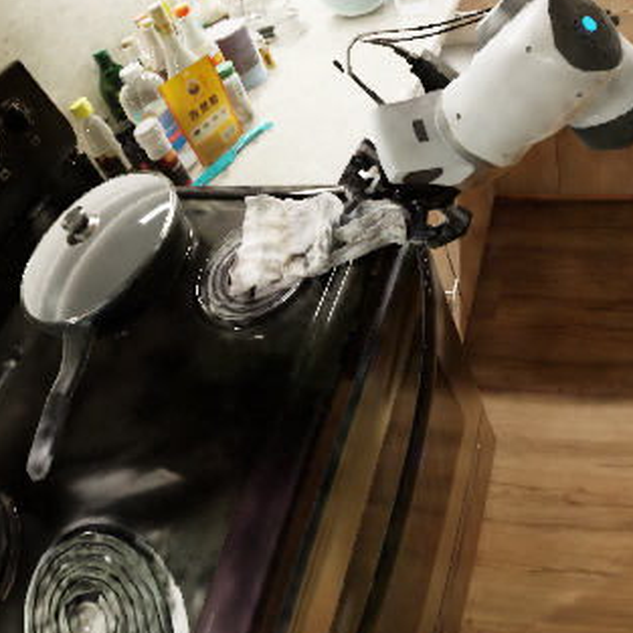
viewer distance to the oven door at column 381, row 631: 64cm
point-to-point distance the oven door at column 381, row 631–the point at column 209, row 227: 60cm
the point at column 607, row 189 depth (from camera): 145cm
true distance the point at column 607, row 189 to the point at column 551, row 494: 95cm
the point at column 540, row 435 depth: 127cm
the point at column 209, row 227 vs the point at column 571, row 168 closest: the point at column 209, row 227
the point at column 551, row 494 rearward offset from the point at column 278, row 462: 69cm
